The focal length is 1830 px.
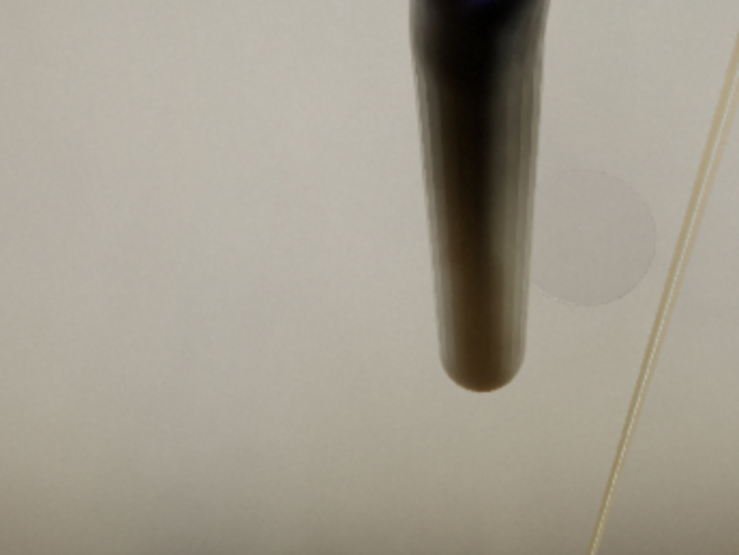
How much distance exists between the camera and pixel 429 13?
0.772ft

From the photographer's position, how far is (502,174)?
27.9cm

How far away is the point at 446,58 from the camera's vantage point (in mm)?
243

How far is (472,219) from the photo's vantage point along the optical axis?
0.295 m

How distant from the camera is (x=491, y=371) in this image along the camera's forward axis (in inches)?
14.95

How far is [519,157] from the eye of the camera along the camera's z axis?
0.905 ft

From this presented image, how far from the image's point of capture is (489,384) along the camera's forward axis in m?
0.389

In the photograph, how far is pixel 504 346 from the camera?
0.366 m
